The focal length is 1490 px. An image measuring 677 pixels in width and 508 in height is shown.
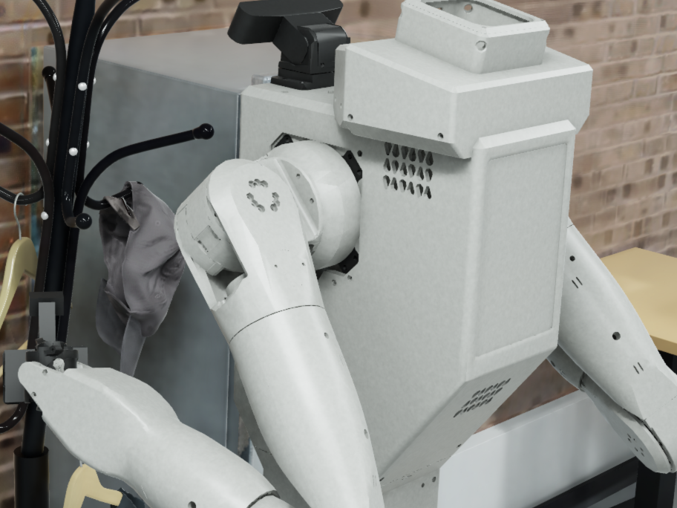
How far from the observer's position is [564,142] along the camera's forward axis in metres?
1.722

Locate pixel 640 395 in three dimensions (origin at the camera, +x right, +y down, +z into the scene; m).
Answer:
(0.392, 0.183, 1.942)

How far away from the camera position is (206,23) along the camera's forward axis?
293.2cm

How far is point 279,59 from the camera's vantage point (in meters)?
2.564

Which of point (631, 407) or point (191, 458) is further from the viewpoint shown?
point (631, 407)

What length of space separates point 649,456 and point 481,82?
643 mm

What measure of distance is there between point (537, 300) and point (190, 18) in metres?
1.355

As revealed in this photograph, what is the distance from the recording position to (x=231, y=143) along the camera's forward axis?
228.3 cm

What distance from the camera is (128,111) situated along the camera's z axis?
2.440 meters

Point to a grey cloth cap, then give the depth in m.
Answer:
(142, 282), 2.164 m

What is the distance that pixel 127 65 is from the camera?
7.965ft

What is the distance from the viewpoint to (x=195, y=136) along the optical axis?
201.7cm

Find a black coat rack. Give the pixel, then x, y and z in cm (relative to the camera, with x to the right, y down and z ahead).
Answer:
[70,88], at (-36.8, -22.8, 204.7)

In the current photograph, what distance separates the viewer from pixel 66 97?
2.052 m

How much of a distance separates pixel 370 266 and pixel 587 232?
2.449 m

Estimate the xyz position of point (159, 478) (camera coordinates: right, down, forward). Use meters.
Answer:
(-0.194, 0.243, 1.627)

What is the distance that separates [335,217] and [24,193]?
1139 mm

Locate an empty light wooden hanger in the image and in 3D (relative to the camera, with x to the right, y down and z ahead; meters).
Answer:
[22,262], at (-0.450, 0.012, 2.132)

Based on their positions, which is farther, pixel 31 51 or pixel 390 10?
pixel 390 10

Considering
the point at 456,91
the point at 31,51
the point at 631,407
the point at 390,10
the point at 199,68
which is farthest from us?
the point at 390,10
